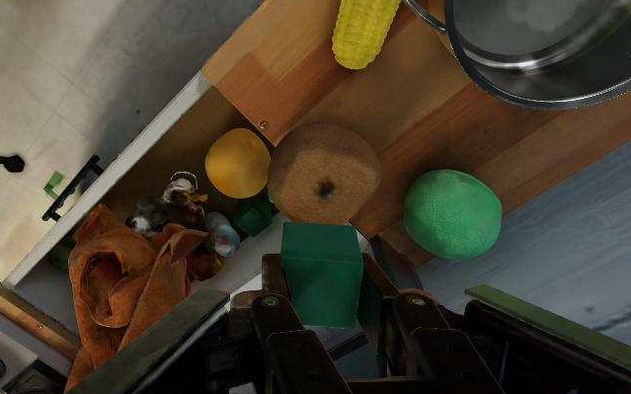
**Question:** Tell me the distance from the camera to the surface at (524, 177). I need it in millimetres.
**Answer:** 354 millimetres.

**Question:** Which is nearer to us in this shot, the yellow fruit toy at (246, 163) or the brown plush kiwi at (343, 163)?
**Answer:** The brown plush kiwi.

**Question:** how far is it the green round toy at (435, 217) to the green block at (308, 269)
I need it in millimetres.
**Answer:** 177 millimetres.

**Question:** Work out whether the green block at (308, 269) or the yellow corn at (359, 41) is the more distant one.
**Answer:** The yellow corn.

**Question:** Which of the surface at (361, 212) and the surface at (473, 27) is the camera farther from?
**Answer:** The surface at (361, 212).

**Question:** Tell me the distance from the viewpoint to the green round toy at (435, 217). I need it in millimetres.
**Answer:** 308 millimetres.

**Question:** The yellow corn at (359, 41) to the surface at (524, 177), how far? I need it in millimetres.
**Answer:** 176 millimetres.

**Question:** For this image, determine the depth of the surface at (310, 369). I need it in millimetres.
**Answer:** 88 millimetres.

